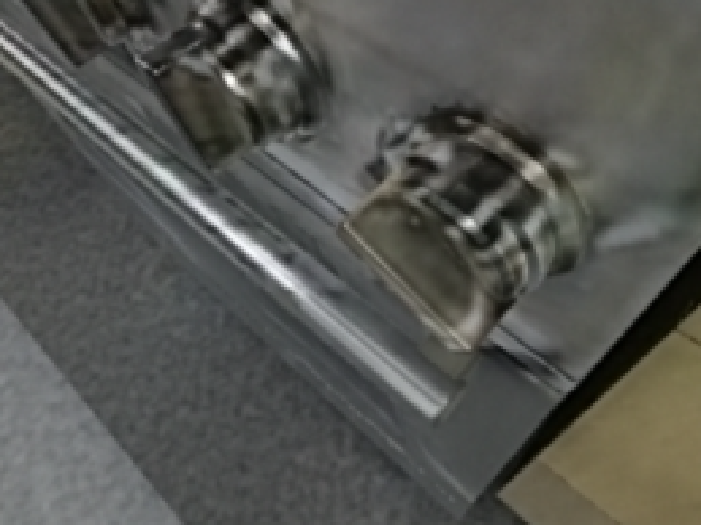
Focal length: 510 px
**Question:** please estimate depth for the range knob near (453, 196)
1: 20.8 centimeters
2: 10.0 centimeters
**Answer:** 2

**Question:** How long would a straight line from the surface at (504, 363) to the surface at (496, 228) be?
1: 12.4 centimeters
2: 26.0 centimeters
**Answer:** 1

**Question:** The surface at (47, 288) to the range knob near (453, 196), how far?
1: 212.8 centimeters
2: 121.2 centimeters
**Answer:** 2

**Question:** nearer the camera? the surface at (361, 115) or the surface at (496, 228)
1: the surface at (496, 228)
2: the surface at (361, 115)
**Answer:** 1

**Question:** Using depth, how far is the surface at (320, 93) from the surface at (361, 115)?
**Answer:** 1.4 centimeters

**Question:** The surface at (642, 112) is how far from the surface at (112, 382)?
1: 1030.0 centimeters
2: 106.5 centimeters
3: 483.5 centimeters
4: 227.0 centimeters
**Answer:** 2

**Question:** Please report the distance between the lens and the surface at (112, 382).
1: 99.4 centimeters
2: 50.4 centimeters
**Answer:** 1

